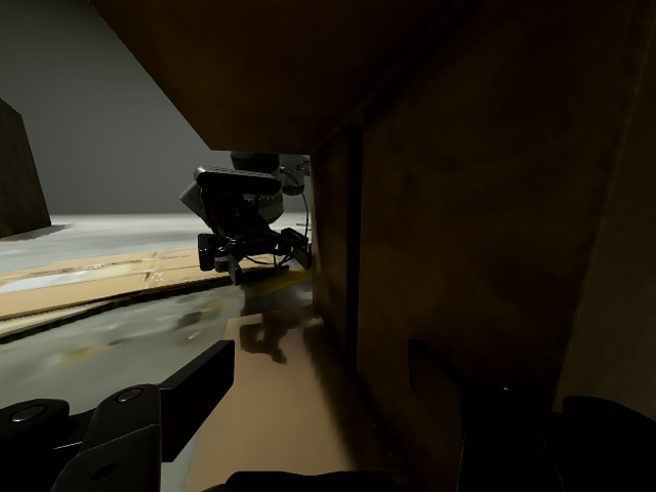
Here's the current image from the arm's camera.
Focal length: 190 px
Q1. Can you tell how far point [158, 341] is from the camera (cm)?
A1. 25.6 centimetres from the camera.

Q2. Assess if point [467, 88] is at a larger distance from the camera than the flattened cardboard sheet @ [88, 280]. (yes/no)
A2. no

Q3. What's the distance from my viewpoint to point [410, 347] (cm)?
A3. 9.2 centimetres or so.

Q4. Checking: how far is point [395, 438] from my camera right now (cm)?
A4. 14.3 centimetres or so.

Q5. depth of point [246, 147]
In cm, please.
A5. The depth is 25.0 centimetres.

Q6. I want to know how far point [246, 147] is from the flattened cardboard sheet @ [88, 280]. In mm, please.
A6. Around 467 millimetres, point to point.

